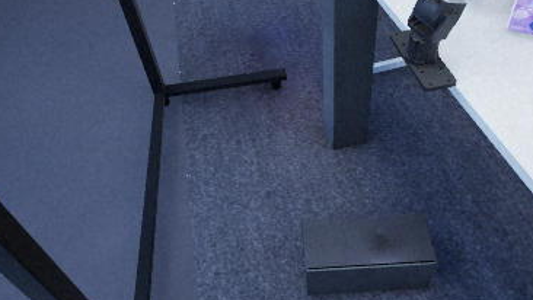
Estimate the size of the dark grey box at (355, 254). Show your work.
Physical span: about 37.5 cm
Edge pixels: (304, 258), (433, 250)
Span in the image = sqrt((433 - 304)^2 + (258 - 250)^2) = 129 px
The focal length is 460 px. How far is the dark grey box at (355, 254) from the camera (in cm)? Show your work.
Depth = focal length * physical span / span in the image = 460 * 37.5 / 129 = 133.7 cm
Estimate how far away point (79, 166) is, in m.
1.945
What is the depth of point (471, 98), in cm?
95.0
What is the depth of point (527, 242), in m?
1.508
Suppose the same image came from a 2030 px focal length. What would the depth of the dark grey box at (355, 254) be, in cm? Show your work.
Depth = focal length * physical span / span in the image = 2030 * 37.5 / 129 = 590.1 cm
